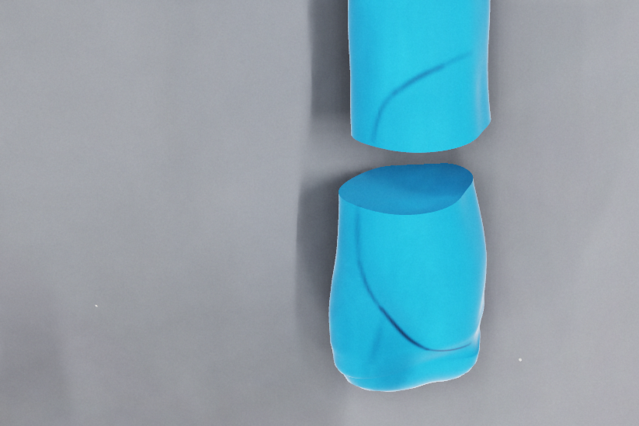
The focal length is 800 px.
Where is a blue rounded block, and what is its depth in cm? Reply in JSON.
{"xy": [382, 285], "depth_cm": 15.5}
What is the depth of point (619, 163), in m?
0.168
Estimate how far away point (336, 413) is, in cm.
20.2
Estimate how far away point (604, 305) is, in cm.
18.6
